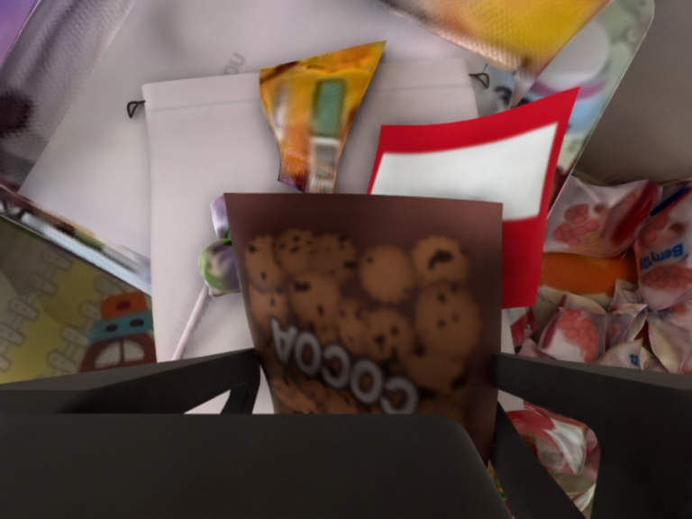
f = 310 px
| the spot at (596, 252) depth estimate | 35.0 centimeters |
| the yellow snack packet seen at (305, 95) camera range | 15.2 centimeters |
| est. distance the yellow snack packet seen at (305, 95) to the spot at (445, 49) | 8.1 centimeters |
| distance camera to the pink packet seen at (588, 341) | 32.2 centimeters |
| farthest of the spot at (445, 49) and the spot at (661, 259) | The spot at (661, 259) |
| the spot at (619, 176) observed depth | 35.1 centimeters |
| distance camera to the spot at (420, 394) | 8.5 centimeters |
